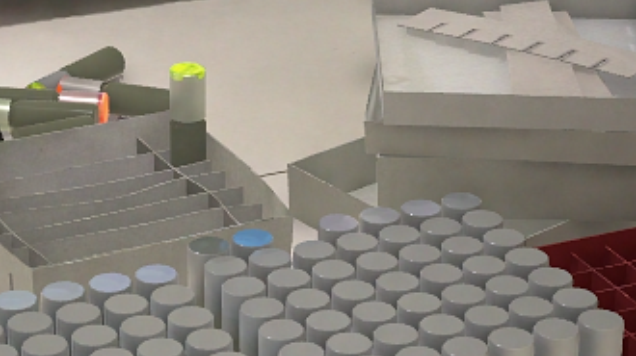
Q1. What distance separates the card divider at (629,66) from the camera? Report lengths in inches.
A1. Approx. 41.1 in

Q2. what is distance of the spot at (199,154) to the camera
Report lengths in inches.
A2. Approx. 43.2 in

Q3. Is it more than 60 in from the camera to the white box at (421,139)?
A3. No

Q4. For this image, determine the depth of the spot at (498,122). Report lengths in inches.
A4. Approx. 39.5 in

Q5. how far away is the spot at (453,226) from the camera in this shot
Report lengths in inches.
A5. Approx. 36.5 in

